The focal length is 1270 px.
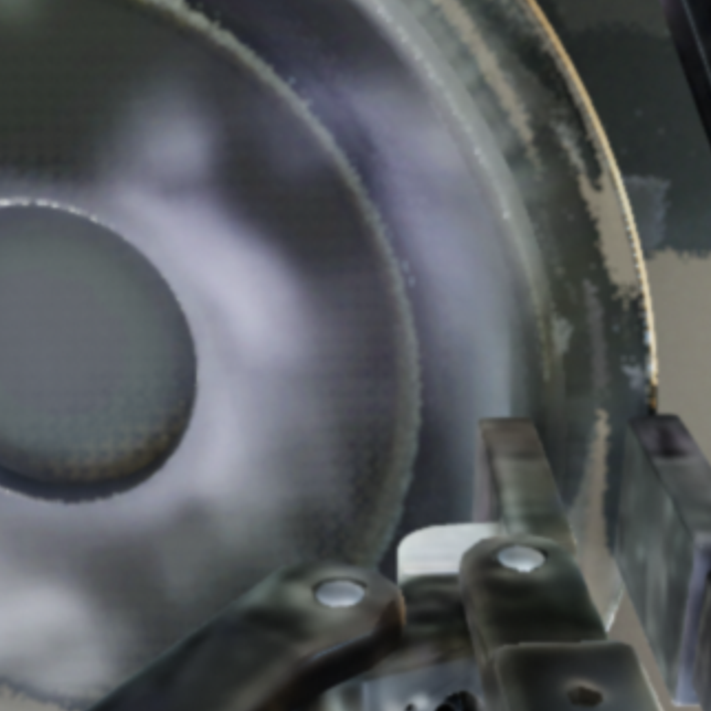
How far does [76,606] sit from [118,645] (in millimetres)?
10

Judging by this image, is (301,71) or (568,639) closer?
(568,639)

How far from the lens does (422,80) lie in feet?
0.523

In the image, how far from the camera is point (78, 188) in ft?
0.641

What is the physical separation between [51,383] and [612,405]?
0.318 feet

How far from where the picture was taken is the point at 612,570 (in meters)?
0.173

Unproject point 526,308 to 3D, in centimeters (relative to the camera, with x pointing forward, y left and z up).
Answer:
(16.5, -2.2, 0.6)

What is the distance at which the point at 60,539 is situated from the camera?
8.49 inches

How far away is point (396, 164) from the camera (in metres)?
0.177

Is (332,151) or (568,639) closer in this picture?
(568,639)

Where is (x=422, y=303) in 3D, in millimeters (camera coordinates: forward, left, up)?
(187, -10, 7)

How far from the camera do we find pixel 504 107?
0.506ft

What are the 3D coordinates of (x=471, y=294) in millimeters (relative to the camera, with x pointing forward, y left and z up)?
(177, -16, 8)

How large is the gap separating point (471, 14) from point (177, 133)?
0.055 m

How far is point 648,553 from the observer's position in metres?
0.153

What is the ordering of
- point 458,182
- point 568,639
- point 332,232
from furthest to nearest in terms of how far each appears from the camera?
1. point 332,232
2. point 458,182
3. point 568,639

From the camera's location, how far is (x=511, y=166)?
0.157 meters

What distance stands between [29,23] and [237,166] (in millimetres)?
35

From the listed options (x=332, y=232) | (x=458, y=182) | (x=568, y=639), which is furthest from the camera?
(x=332, y=232)

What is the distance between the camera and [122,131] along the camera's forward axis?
19.0cm

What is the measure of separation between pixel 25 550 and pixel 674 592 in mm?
120

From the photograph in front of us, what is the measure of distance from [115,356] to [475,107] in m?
0.082

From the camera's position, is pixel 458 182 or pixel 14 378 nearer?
pixel 458 182
